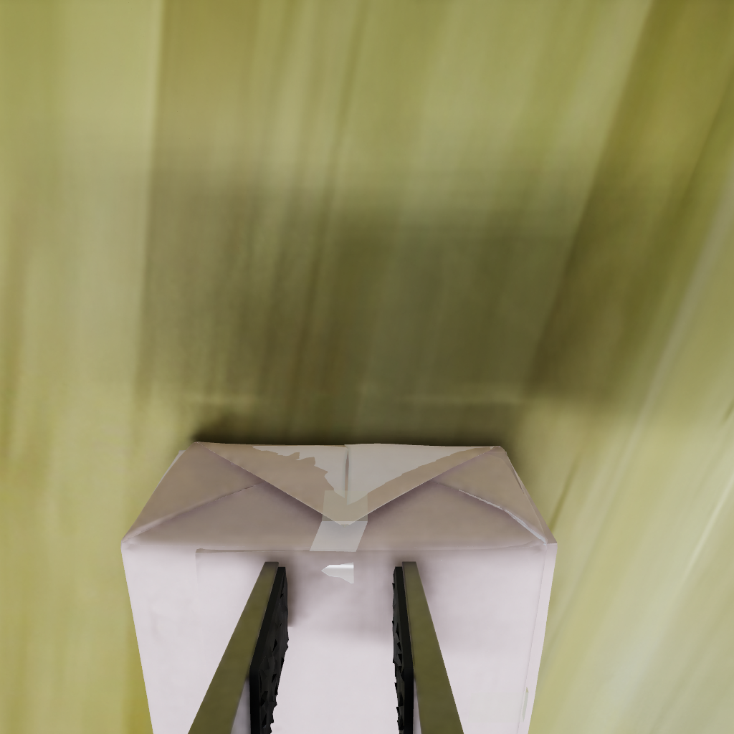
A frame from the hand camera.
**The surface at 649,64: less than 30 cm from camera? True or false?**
True

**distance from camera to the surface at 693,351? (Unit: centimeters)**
21.6

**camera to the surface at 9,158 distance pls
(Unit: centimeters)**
19.1

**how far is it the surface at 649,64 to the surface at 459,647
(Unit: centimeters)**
18.4

